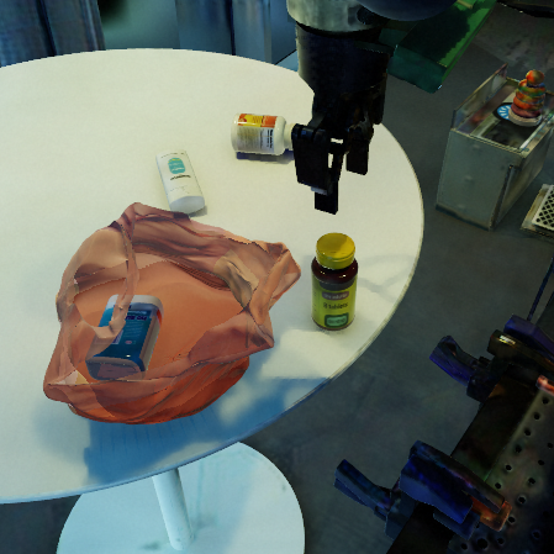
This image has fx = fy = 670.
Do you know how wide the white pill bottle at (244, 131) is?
5.4 cm

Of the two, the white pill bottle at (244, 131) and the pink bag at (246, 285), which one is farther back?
The white pill bottle

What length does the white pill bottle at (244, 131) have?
8.3 cm

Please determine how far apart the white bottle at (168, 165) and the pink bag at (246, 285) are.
30.6 cm

